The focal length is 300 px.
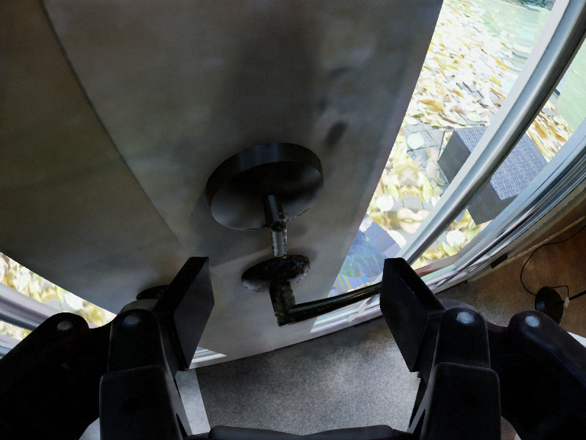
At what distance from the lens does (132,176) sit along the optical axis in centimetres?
12.6

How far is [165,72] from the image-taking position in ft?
0.29

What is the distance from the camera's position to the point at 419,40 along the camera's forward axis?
103mm

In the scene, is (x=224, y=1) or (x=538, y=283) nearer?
(x=224, y=1)

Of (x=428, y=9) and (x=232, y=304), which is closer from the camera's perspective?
(x=428, y=9)

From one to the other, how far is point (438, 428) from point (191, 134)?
0.405 ft

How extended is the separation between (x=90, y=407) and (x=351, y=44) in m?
0.14

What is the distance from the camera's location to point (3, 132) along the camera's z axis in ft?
0.25

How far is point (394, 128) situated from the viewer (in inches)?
5.95

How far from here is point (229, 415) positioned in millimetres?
939

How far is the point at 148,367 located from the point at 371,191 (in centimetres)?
18.6

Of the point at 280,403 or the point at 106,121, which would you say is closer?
the point at 106,121

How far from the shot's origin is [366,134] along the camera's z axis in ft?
0.49

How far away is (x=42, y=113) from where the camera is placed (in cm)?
8.0

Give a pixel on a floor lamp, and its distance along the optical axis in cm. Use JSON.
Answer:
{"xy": [550, 300], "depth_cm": 108.1}

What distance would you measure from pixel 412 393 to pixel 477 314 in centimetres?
119.9

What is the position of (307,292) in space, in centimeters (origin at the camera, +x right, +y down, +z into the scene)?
(1.9, 9.9, 40.1)

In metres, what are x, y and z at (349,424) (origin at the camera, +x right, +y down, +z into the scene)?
(0.211, 0.758, 0.926)
